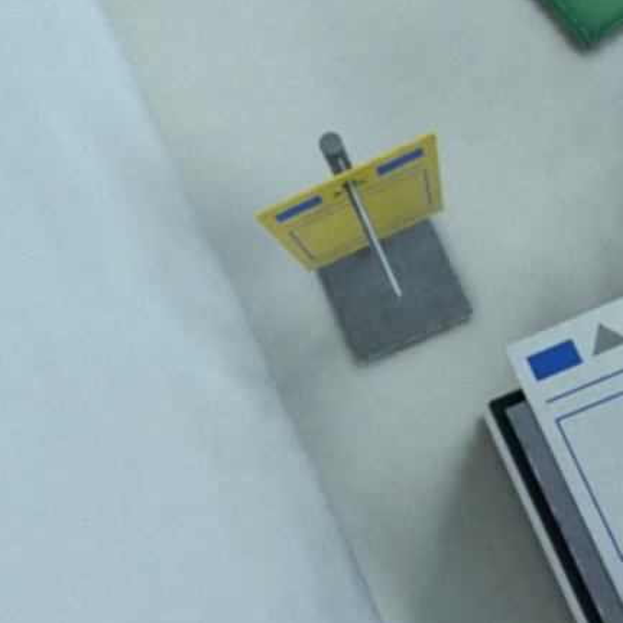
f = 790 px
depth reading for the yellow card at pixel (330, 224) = 18 inches.
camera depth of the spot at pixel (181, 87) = 26 inches.
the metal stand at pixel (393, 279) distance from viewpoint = 15 inches.
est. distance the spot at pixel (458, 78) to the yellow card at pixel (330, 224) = 9 inches.
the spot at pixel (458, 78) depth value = 24 inches.
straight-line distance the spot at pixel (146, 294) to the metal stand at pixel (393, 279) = 5 inches.
